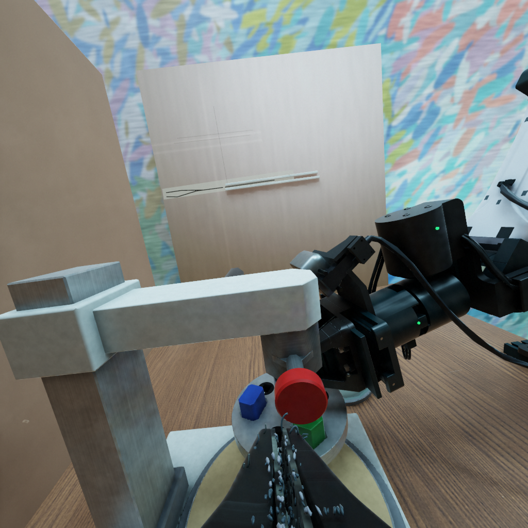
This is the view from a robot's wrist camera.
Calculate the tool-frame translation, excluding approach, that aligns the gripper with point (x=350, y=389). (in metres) Right: 0.074m, down: 0.057m.
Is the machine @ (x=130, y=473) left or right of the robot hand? Left.
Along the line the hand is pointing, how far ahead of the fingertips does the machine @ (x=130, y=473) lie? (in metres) Around 0.091m.
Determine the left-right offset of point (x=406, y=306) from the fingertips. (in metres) Right: 0.131m.
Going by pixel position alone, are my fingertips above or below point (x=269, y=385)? Below.
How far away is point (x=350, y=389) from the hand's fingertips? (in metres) Around 0.161m.
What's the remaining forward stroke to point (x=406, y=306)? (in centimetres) Around 14.2cm.
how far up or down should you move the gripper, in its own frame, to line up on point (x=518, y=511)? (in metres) Down: 0.179m.
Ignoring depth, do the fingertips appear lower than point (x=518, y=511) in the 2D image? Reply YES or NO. NO.
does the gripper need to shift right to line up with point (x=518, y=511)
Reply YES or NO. YES.
